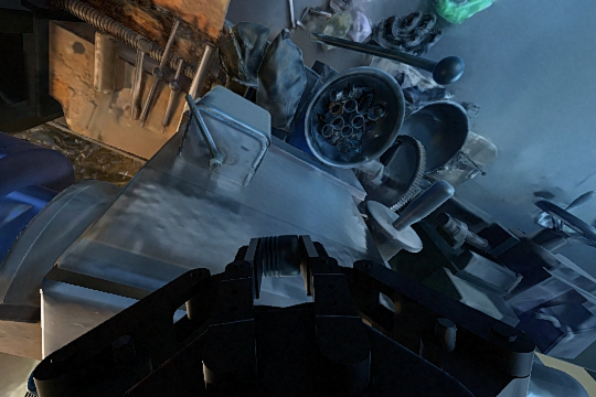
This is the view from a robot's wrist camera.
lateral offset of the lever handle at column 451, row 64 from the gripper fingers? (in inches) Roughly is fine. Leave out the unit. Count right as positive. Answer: +11
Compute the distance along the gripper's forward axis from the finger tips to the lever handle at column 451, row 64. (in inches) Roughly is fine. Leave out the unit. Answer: 10
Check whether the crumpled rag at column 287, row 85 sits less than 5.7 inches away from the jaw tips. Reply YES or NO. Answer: NO
